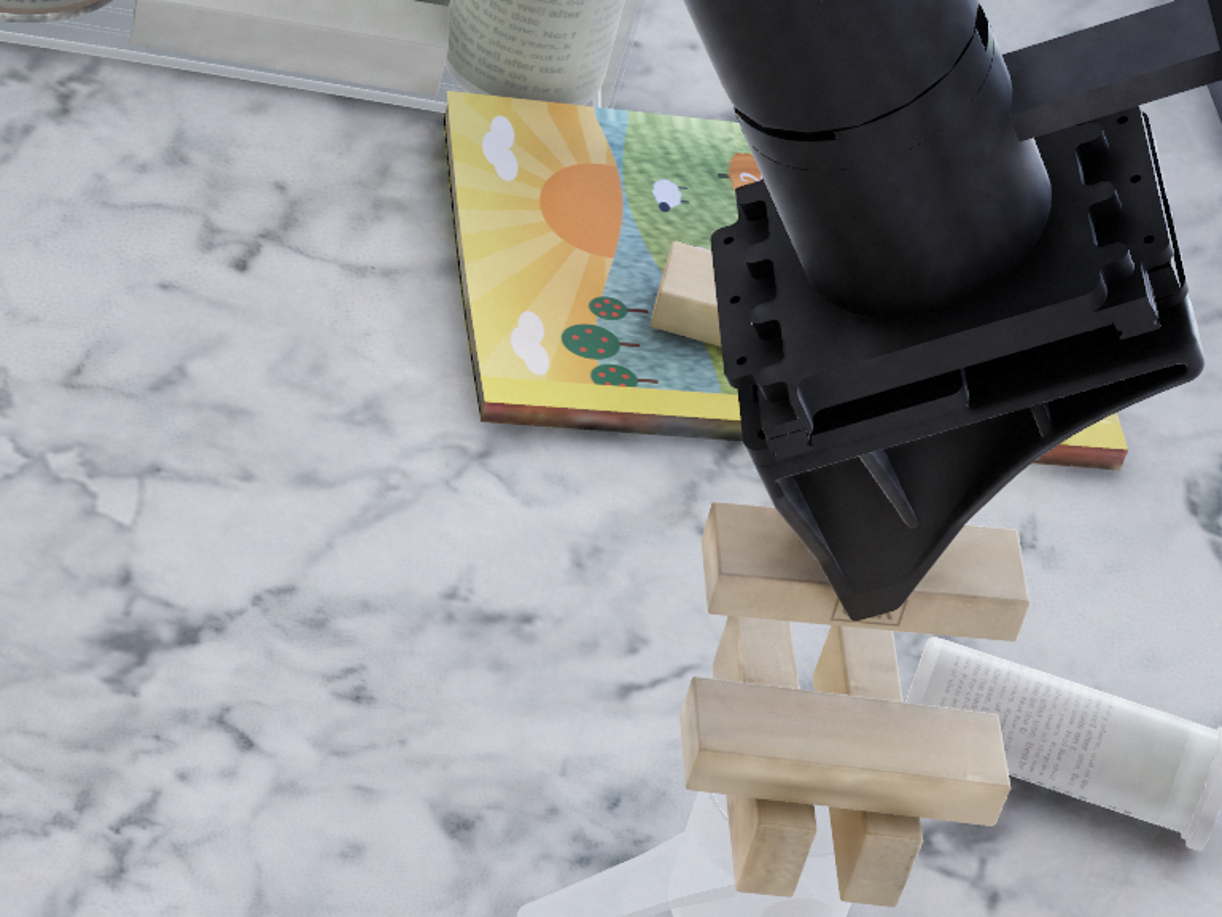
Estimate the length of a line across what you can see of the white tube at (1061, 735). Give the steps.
Physical size ≈ 7.9 cm
Edge pixels: (911, 685), (1204, 783)
Apparent size = √((1204 - 911)² + (783 - 685)²) = 309 px
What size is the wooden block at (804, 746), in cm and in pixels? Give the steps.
Physical size ≈ 7.8 cm
Edge pixels: (681, 732), (1008, 771)
Apparent size = √((1008 - 681)² + (771 - 732)²) = 329 px
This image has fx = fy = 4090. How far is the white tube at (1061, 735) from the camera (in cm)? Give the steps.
Distance from the camera = focal length · physical size / apparent size = 4090 · 7.9 / 309 = 104.6 cm
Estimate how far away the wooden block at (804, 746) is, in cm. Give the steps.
Distance from the camera = focal length · physical size / apparent size = 4090 · 7.8 / 329 = 97.0 cm
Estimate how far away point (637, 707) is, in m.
1.079
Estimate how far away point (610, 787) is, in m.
1.056
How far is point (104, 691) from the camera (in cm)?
104.7
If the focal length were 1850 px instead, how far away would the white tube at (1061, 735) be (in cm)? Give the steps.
Distance from the camera = focal length · physical size / apparent size = 1850 · 7.9 / 309 = 47.3 cm
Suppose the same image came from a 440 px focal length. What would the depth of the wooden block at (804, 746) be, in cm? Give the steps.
Distance from the camera = focal length · physical size / apparent size = 440 · 7.8 / 329 = 10.4 cm
